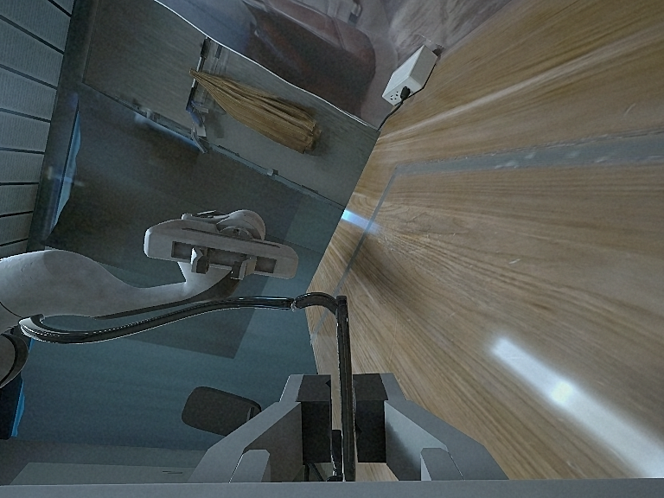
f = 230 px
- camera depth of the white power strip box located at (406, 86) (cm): 53.4
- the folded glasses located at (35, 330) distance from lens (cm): 7.2
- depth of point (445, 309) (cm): 25.9
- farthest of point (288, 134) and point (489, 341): point (288, 134)
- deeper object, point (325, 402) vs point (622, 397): point (622, 397)
